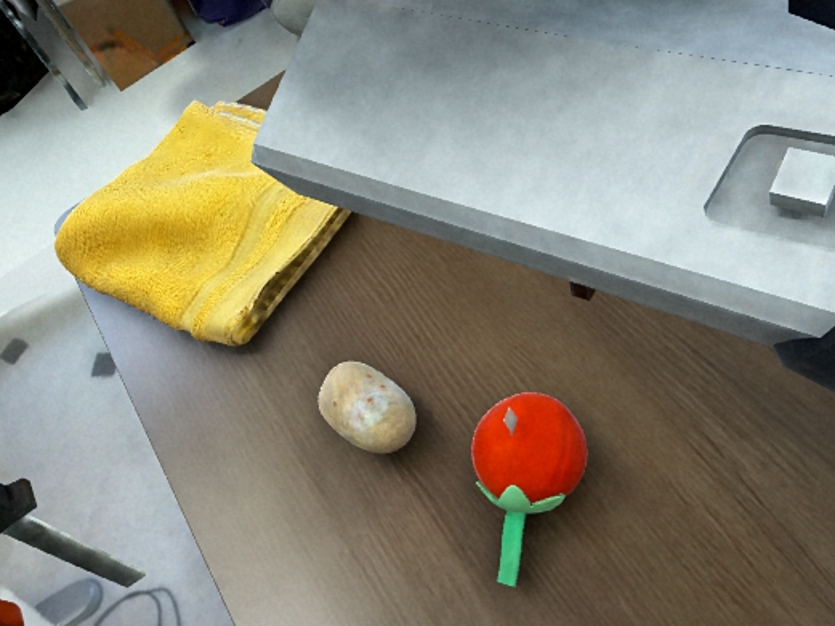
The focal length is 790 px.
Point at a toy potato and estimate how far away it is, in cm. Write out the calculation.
Pixel: (361, 388)
Edge pixels: (326, 377), (409, 440)
Size in pixels = √((409 - 326)² + (440 - 377)²) = 104 px
Physical size ≈ 5.3 cm
Depth = focal length × physical size / size in pixels = 790 × 5.3 / 104 = 40.3 cm
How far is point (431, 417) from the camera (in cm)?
40.6
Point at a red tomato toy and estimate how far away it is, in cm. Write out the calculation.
Pixel: (545, 436)
Edge pixels: (472, 457), (554, 507)
Size in pixels = √((554 - 472)² + (507 - 457)²) = 96 px
Physical size ≈ 4.2 cm
Depth = focal length × physical size / size in pixels = 790 × 4.2 / 96 = 34.6 cm
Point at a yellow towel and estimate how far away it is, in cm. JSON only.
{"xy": [177, 268], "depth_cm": 49.1}
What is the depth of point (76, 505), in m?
1.330
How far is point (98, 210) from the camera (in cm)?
50.7
